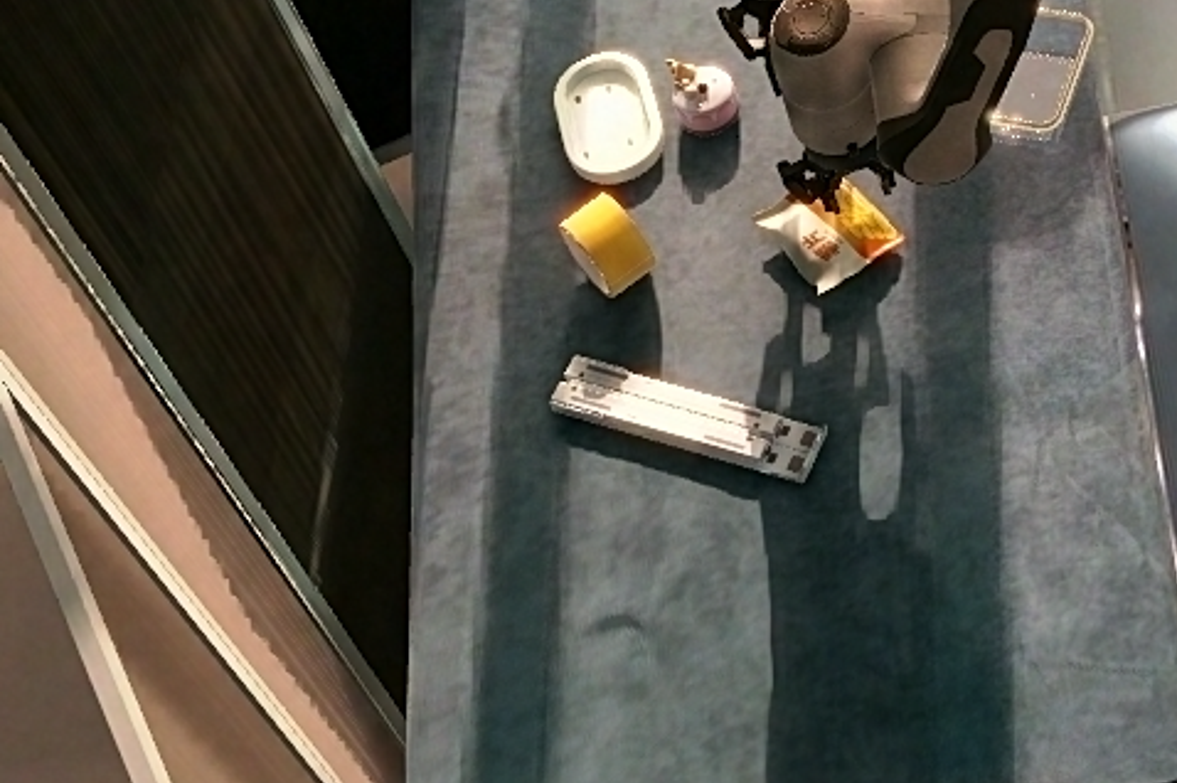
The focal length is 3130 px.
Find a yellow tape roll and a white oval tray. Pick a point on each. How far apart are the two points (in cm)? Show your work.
Yellow tape roll: pixel (592, 232), depth ≈ 305.8 cm
White oval tray: pixel (602, 99), depth ≈ 325.6 cm
Offset across the image ≈ 13.6 cm
Depth offset = 325.6 − 305.8 = 19.8 cm
Straight-line distance = √(offset across the image² + depth offset²) = √(13.6² + 19.8²) = 24.0 cm
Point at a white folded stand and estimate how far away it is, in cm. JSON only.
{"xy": [757, 446], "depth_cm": 295.9}
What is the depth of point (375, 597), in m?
3.43
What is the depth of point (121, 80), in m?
2.85
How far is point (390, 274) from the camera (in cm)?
350.6
